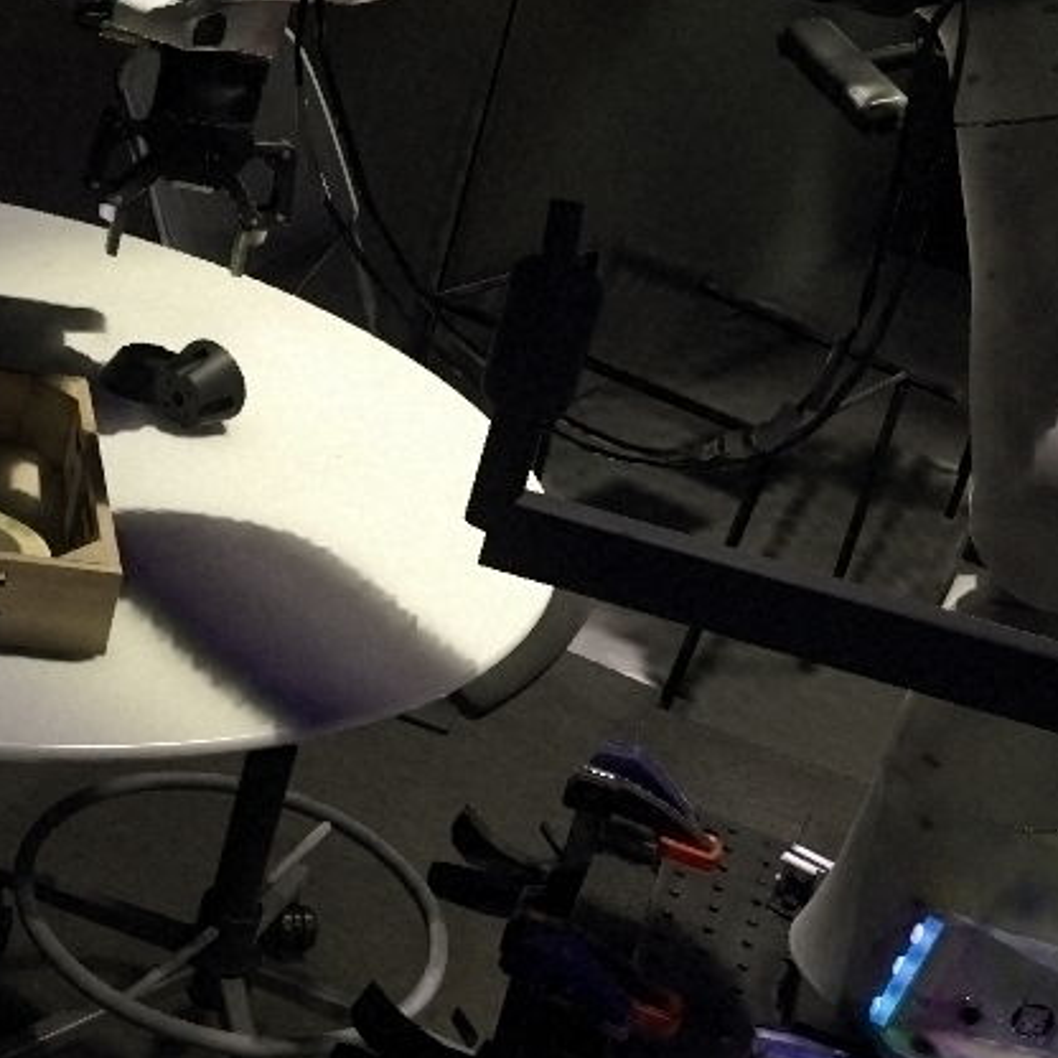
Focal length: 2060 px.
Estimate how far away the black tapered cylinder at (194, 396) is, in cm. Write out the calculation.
True span ≈ 6.4 cm
Opposite edges: (170, 421), (233, 358)
Apparent span = √((233 − 170)² + (421 − 358)²) = 89 px
Distance from the camera = focal length × true span ÷ apparent span = 2060 × 6.4 ÷ 89 = 148.1 cm
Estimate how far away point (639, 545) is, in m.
0.708
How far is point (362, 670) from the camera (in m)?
1.196
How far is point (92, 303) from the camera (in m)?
1.669
